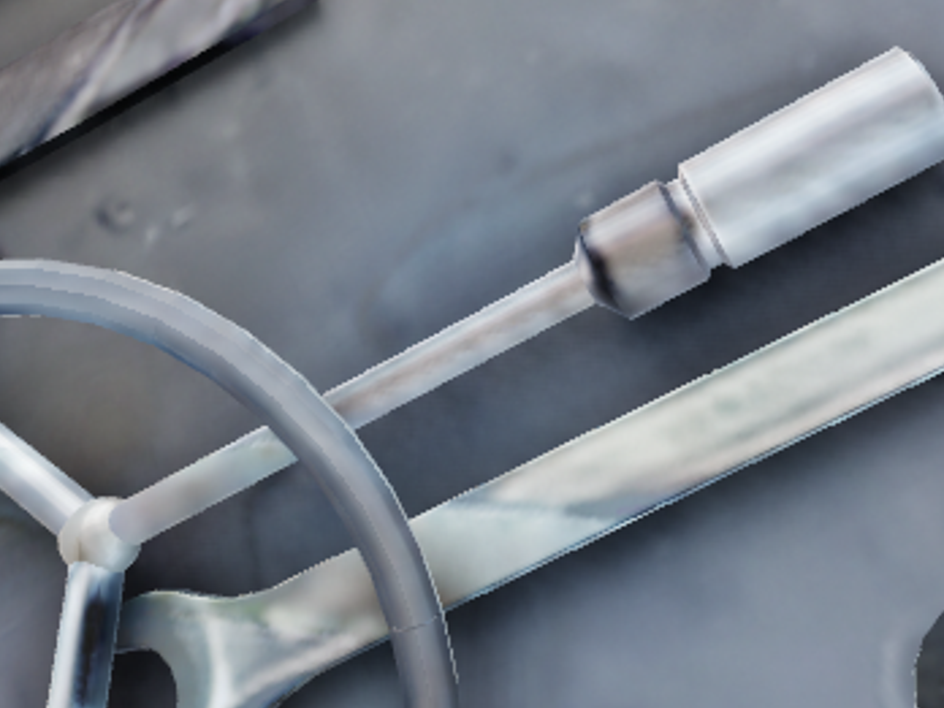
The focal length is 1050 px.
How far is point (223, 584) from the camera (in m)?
0.16
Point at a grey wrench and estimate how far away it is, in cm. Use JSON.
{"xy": [855, 340], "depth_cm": 13.5}
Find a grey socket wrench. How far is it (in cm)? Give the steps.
Location: (869, 118)
Opposite edges: (610, 205), (663, 303)
Size in pixels = √((663 - 610)² + (303 - 205)²) = 111 px
Actual size ≈ 1.5 cm
Depth = focal length × actual size / size in pixels = 1050 × 1.5 / 111 = 14.2 cm
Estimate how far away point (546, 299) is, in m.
0.15
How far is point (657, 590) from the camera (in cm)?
14.1
